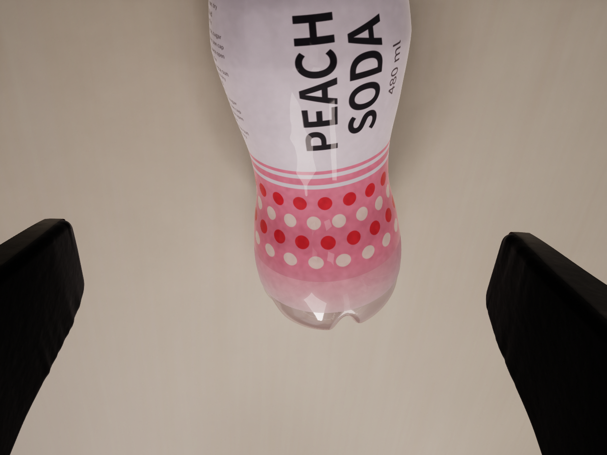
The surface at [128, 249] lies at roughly 29 cm from the camera.
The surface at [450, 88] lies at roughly 27 cm from the camera.
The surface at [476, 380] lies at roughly 41 cm from the camera.
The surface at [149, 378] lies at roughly 34 cm from the camera.
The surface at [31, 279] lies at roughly 11 cm from the camera.
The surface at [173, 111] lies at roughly 25 cm from the camera.
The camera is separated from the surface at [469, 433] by 45 cm.
